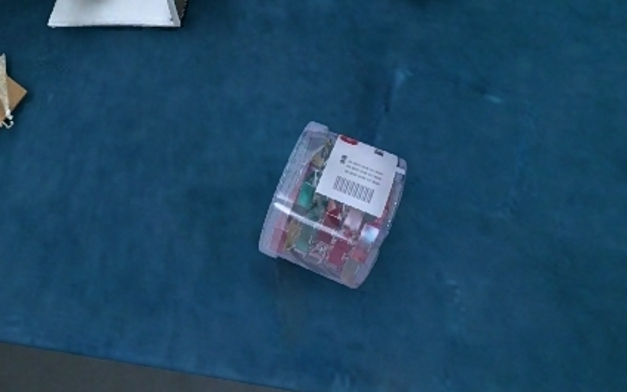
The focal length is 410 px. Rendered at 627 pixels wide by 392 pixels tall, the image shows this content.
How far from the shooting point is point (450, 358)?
0.327 meters

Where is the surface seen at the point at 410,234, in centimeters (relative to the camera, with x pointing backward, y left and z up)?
(-34.9, -7.5, -3.0)

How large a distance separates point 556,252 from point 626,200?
7.2cm

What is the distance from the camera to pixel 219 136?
0.366 metres

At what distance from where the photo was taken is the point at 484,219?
35.5 centimetres

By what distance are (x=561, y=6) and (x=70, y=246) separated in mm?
501

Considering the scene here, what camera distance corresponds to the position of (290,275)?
33.6 cm

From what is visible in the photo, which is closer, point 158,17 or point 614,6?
point 158,17

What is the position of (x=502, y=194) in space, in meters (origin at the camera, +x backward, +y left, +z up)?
(-0.361, -0.149, 0.003)

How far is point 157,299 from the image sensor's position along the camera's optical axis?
0.326 metres

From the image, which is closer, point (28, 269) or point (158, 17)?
point (28, 269)

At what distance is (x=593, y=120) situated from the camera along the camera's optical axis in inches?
15.03

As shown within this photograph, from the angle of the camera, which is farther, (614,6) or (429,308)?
(614,6)

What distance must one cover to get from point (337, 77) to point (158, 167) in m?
0.186

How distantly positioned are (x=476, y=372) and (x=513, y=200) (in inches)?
5.28

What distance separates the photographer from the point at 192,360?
0.317 m

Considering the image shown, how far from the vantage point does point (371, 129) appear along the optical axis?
373mm
